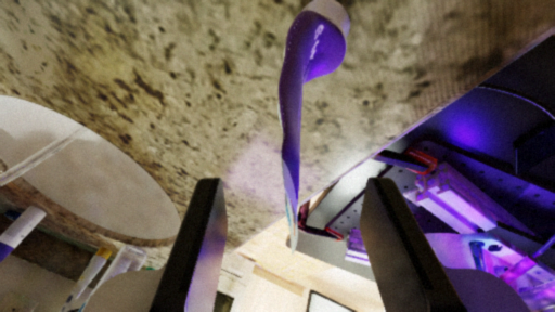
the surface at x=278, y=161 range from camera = 271 mm
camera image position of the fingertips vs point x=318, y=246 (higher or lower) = higher
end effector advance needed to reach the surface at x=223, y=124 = 164 mm
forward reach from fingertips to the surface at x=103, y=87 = 190 mm
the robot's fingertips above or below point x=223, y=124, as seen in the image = below
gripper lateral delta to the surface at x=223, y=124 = 54 mm left
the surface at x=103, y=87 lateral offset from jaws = 168 mm left
